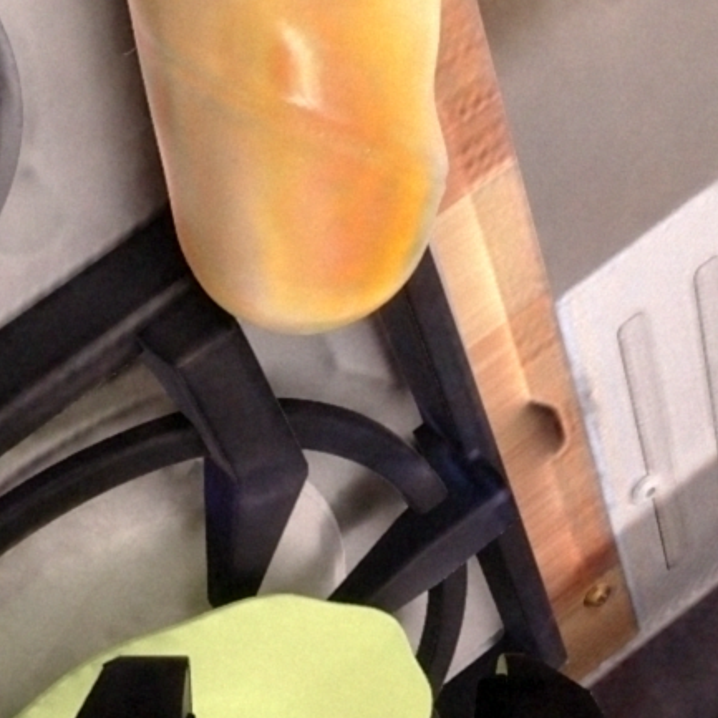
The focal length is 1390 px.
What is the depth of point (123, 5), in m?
0.15
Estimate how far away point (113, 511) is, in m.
0.19
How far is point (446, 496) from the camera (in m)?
0.21
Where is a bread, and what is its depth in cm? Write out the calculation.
Position in the image: (344, 24)
Endpoints: (147, 98), (439, 39)
Size in pixels = sqrt((439 - 147)^2 + (98 - 39)^2) = 298 px
Actual size: about 3.1 cm
Distance from the camera = focal length * actual size / size in pixels = 1390 * 3.1 / 298 = 14.5 cm
